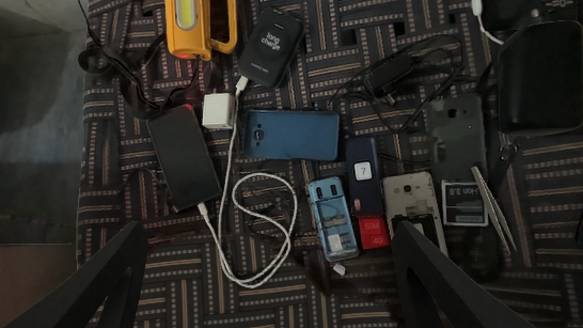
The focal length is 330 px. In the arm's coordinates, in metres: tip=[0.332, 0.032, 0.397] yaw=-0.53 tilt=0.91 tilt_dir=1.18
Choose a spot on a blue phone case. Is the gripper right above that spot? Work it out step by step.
Blue phone case: at (261, 137)
Going straight down, the gripper lands at: (318, 224)
Error right in the image ≈ -0.083 m
Error up in the image ≈ 0.133 m
Image right, in the arm's axes = (cos(yaw), sin(yaw)) = (cos(-0.53), sin(-0.53)) = (0.863, -0.506)
Image up, in the arm's axes = (-sin(yaw), cos(yaw)) = (0.506, 0.863)
Move = error right · image right + error up · image up = -0.083 · (0.863, -0.506) + 0.133 · (0.506, 0.863) = (-0.004, 0.157) m
Target = tip + move = (0.332, 0.032) + (-0.004, 0.157) = (0.328, 0.189) m
Length of the move = √((-0.004)² + 0.157²) = 0.157 m
Lined up (within 0.02 m)? 0.157 ≥ 0.02, so no
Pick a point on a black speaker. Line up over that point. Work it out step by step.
Black speaker: at (546, 77)
Going straight down, the gripper lands at: (318, 224)
Error right in the image ≈ 0.257 m
Error up in the image ≈ 0.157 m
Image right, in the arm's axes = (cos(yaw), sin(yaw)) = (cos(-0.53), sin(-0.53)) = (0.863, -0.506)
Image up, in the arm's axes = (-sin(yaw), cos(yaw)) = (0.506, 0.863)
Move = error right · image right + error up · image up = 0.257 · (0.863, -0.506) + 0.157 · (0.506, 0.863) = (0.301, 0.005) m
Target = tip + move = (0.332, 0.032) + (0.301, 0.005) = (0.633, 0.037) m
Length of the move = √(0.301² + 0.005²) = 0.301 m
Already lined up (within 0.02 m)? 0.301 ≥ 0.02, so no
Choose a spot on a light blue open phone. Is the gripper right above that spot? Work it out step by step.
Light blue open phone: at (317, 193)
Going straight down, the gripper lands at: (318, 224)
Error right in the image ≈ 0.000 m
Error up in the image ≈ 0.045 m
Image right, in the arm's axes = (cos(yaw), sin(yaw)) = (cos(-0.53), sin(-0.53)) = (0.863, -0.506)
Image up, in the arm's axes = (-sin(yaw), cos(yaw)) = (0.506, 0.863)
Move = error right · image right + error up · image up = 0.000 · (0.863, -0.506) + 0.045 · (0.506, 0.863) = (0.023, 0.039) m
Target = tip + move = (0.332, 0.032) + (0.023, 0.039) = (0.355, 0.071) m
Length of the move = √(0.023² + 0.039²) = 0.045 m
Lined up (within 0.02 m)? 0.045 ≥ 0.02, so no
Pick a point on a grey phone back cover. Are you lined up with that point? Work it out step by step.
Grey phone back cover: at (460, 150)
Going straight down, the gripper lands at: (318, 224)
Error right in the image ≈ 0.201 m
Error up in the image ≈ 0.102 m
Image right, in the arm's axes = (cos(yaw), sin(yaw)) = (cos(-0.53), sin(-0.53)) = (0.863, -0.506)
Image up, in the arm's axes = (-sin(yaw), cos(yaw)) = (0.506, 0.863)
Move = error right · image right + error up · image up = 0.201 · (0.863, -0.506) + 0.102 · (0.506, 0.863) = (0.225, -0.014) m
Target = tip + move = (0.332, 0.032) + (0.225, -0.014) = (0.557, 0.018) m
Length of the move = √(0.225² + (-0.014)²) = 0.225 m
Lined up (within 0.02 m)? 0.225 ≥ 0.02, so no
